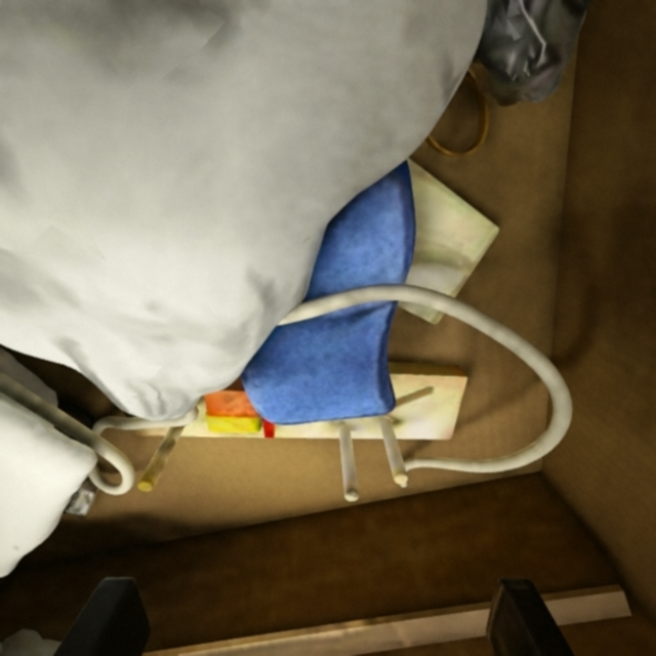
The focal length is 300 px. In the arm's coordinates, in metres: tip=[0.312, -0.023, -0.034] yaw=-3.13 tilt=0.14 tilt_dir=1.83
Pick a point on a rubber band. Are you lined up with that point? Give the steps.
Rubber band: pixel (482, 123)
Spot straight below the gripper: (317, 407)
Gap right in the picture ≈ 0.070 m
Gap up in the picture ≈ 0.113 m
Picture right, in the arm's axes = (cos(yaw), sin(yaw)) = (cos(-3.13), sin(-3.13)) = (-1.000, -0.012)
Picture up, in the arm's axes = (-sin(yaw), cos(yaw)) = (0.012, -1.000)
Move = gap right × picture right + gap up × picture up = 0.070 × (-1.000, -0.012) + 0.113 × (0.012, -1.000) = (-0.069, -0.114) m
Goal = tip + move = (0.312, -0.023) + (-0.069, -0.114) = (0.243, -0.137) m
Length of the move = √((-0.069)² + (-0.114)²) = 0.133 m
Lined up (within 0.02 m)? 0.133 ≥ 0.02, so no
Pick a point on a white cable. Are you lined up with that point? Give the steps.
White cable: pixel (559, 382)
Spot straight below the gripper: (317, 407)
Gap right in the picture ≈ 0.090 m
Gap up in the picture ≈ 0.025 m
Picture right, in the arm's axes = (cos(yaw), sin(yaw)) = (cos(-3.13), sin(-3.13)) = (-1.000, -0.012)
Picture up, in the arm's axes = (-sin(yaw), cos(yaw)) = (0.012, -1.000)
Move = gap right × picture right + gap up × picture up = 0.090 × (-1.000, -0.012) + 0.025 × (0.012, -1.000) = (-0.090, -0.026) m
Goal = tip + move = (0.312, -0.023) + (-0.090, -0.026) = (0.222, -0.049) m
Length of the move = √((-0.090)² + (-0.026)²) = 0.094 m
Lined up (within 0.02 m)? 0.094 ≥ 0.02, so no
